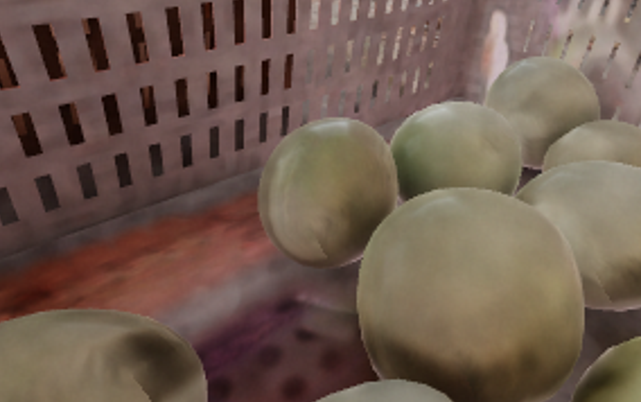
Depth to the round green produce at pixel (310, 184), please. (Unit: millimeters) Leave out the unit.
195
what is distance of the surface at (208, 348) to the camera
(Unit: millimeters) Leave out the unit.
205
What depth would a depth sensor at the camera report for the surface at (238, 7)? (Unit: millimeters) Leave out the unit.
321
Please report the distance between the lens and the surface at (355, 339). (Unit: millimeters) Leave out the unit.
205
